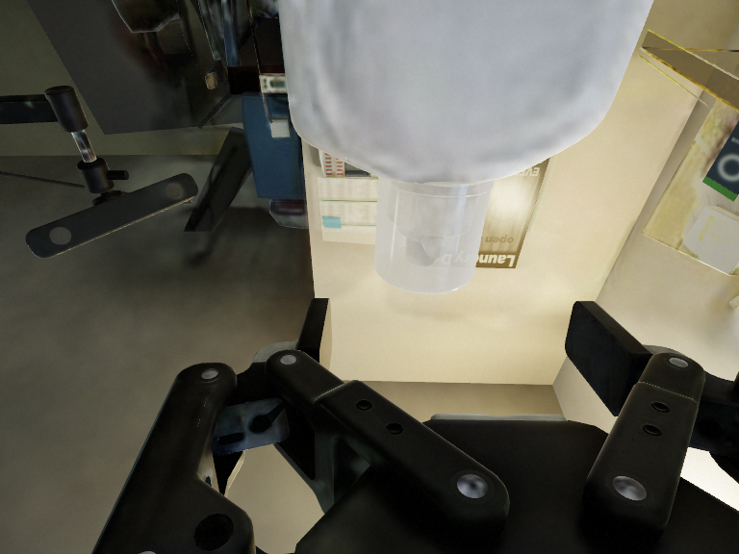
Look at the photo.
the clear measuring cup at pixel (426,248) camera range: 23.3 centimetres
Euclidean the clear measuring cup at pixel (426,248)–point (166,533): 18.5 centimetres
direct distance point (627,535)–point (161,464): 7.9 centimetres
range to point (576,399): 150.3 centimetres
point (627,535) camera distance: 6.7 centimetres
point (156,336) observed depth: 187.0 centimetres
